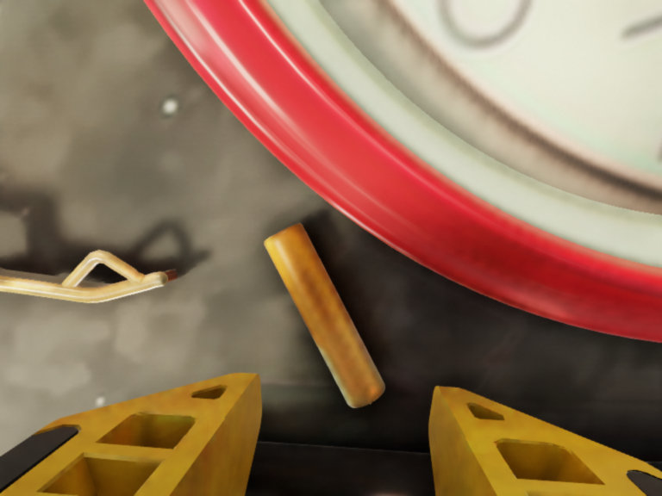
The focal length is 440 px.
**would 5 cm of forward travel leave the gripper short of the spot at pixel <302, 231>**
nope

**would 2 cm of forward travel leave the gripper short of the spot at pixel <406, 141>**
nope

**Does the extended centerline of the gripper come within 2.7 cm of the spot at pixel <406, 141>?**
nope

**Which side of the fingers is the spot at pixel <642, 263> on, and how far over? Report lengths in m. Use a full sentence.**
For the fingers to line up with the spot at pixel <642, 263>, the hand should shift 0.054 m right.

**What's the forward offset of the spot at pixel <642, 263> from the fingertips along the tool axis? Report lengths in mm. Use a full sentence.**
Depth-wise, along the approach, the spot at pixel <642, 263> lies in front of the fingers by 5 mm.

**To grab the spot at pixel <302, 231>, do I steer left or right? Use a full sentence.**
To line up with the spot at pixel <302, 231>, the gripper must shift left.

